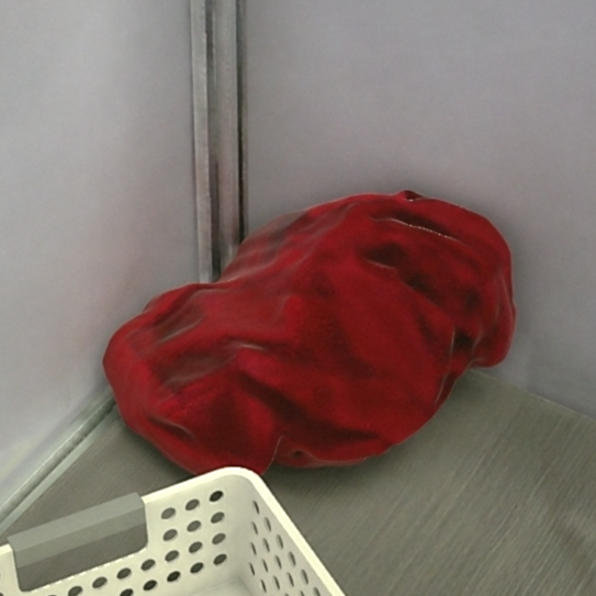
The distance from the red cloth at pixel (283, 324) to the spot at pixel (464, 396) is 15.4 centimetres.
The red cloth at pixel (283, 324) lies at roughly 115.5 centimetres from the camera.
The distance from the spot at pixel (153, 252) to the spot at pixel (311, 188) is 11.9 centimetres.
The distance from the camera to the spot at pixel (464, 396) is 123.8 centimetres.
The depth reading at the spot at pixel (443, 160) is 118.9 centimetres.
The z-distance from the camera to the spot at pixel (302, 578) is 102.0 centimetres.
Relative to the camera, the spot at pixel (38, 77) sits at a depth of 108.8 centimetres.
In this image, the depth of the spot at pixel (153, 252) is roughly 128.6 centimetres.
